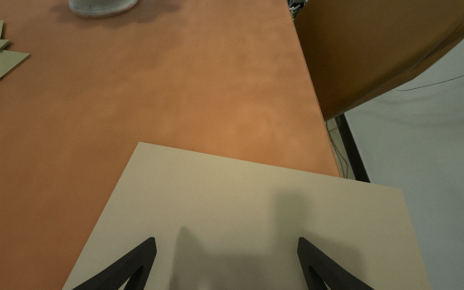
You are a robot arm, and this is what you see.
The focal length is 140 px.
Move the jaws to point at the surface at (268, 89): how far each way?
right 55 mm; up 117 mm
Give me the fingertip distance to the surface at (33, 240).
176 mm
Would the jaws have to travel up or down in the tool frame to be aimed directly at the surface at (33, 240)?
down
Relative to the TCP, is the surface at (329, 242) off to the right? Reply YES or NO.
YES
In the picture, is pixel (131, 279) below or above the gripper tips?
below
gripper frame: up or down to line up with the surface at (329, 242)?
down
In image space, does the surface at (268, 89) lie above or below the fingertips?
above
